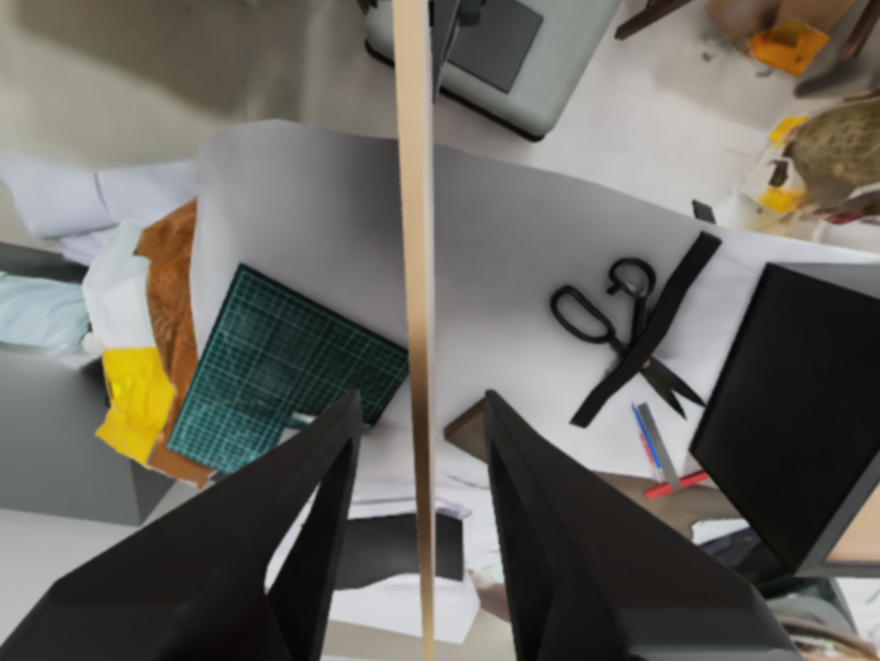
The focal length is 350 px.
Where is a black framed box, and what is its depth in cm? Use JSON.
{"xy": [811, 376], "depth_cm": 32.0}
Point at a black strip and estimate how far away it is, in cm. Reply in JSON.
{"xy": [675, 286], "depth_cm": 37.4}
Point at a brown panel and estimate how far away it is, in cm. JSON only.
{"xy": [421, 150], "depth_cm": 8.7}
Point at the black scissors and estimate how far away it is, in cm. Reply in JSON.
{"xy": [647, 284], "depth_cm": 36.9}
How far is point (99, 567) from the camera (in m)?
0.04
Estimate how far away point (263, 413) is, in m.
0.44
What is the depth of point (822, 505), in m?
0.31
